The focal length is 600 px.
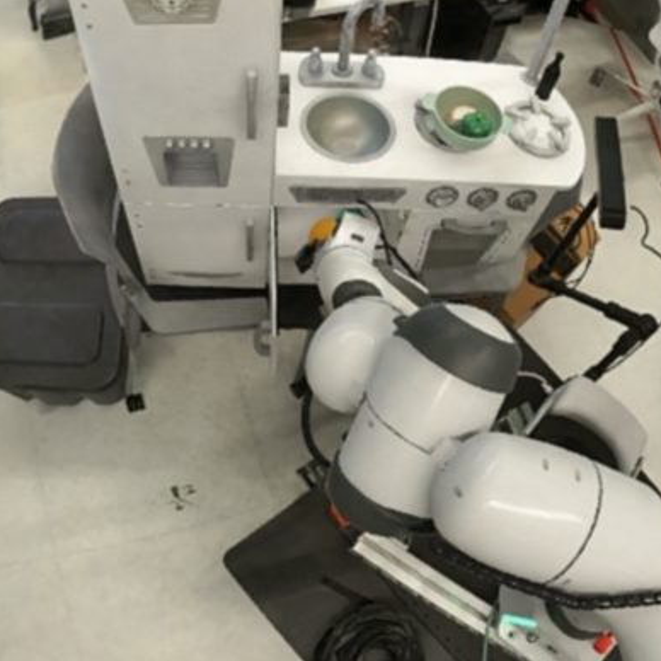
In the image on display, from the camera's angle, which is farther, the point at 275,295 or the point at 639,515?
the point at 275,295

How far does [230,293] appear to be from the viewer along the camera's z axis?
1.284m

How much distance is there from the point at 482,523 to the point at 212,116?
63.3cm

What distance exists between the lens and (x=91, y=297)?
1407 mm

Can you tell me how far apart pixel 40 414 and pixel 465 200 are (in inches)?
50.50

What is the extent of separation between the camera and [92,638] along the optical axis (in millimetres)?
1347

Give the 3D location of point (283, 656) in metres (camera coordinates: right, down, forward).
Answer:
(-0.083, 0.858, 1.413)

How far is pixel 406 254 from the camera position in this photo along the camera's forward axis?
1.151 m

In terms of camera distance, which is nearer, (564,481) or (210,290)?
(564,481)

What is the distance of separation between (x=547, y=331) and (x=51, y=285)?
1.515 m

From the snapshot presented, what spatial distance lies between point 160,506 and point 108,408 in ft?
1.055

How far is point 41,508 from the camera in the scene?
145.4 centimetres

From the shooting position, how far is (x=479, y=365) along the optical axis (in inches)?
17.89

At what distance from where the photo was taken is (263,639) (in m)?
1.423

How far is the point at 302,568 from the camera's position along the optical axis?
0.811 m

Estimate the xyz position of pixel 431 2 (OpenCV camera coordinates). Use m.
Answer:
(0.418, -1.174, 1.945)

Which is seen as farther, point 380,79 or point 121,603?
point 121,603

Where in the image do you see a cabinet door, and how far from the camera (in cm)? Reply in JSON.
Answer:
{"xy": [264, 327], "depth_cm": 92.8}

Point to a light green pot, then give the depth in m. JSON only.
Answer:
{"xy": [448, 135], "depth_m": 0.888}
